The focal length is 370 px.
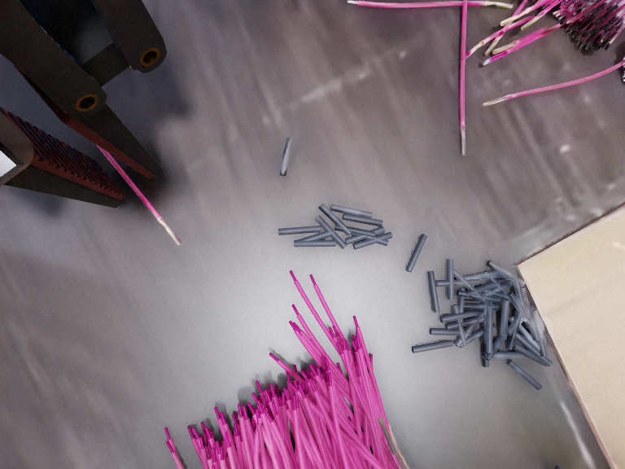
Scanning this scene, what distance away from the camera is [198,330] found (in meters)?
0.171

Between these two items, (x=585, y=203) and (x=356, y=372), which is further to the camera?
(x=585, y=203)

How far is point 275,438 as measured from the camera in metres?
0.155

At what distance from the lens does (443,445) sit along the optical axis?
0.574ft

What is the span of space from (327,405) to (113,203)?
0.128 metres

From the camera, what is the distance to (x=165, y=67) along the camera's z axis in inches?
7.19

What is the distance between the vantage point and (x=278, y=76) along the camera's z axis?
0.187 m

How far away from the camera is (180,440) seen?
166 mm

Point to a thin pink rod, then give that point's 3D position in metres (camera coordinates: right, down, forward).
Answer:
(138, 191), at (-0.082, -0.020, 0.173)

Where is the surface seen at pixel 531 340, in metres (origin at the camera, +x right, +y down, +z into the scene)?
(0.107, 0.052, 0.179)

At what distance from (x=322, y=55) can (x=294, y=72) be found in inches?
0.69

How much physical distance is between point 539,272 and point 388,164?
0.093m

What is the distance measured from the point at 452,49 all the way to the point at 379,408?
0.186m

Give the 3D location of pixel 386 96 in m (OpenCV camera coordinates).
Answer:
(0.039, -0.072, 0.191)

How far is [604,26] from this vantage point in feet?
0.604

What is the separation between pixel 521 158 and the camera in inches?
7.60

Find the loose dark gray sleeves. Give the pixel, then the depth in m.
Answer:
(535, 345), 0.178 m

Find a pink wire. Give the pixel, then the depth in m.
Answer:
[464, 152], 0.188 m
